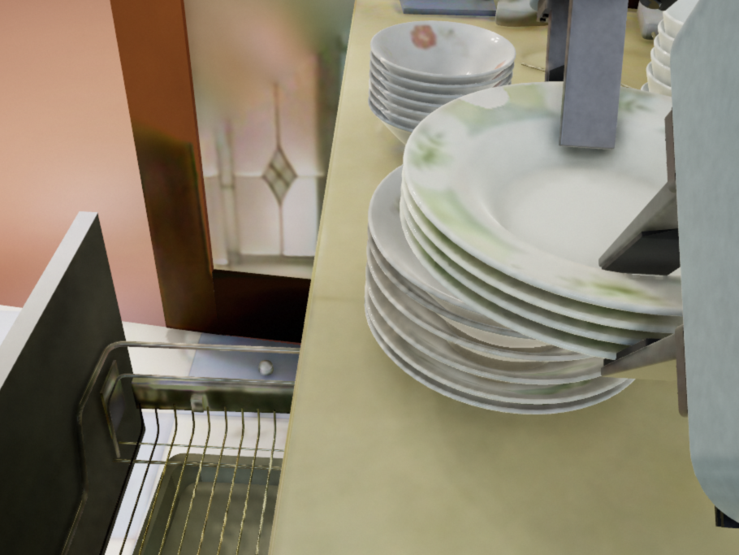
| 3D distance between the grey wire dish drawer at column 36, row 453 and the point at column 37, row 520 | 6 centimeters. |
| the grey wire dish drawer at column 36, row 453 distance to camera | 67 centimeters. |
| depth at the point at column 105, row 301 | 83 centimeters. |
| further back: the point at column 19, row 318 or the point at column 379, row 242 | The point at column 19, row 318. |
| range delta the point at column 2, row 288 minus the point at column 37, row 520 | 125 centimeters. |
